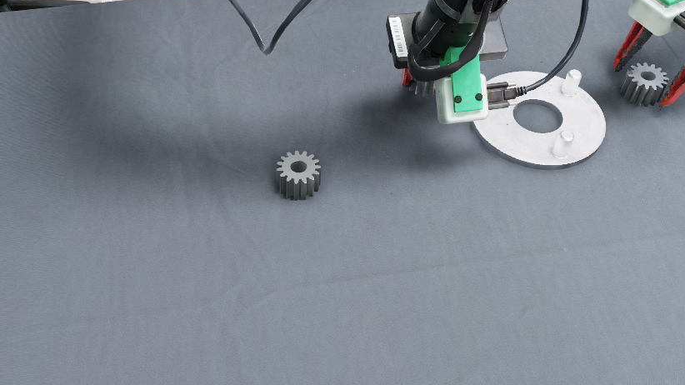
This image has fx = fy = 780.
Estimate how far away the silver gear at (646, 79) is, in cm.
83.6
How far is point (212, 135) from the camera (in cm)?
80.1
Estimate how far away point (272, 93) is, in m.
0.840
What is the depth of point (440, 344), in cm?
65.5
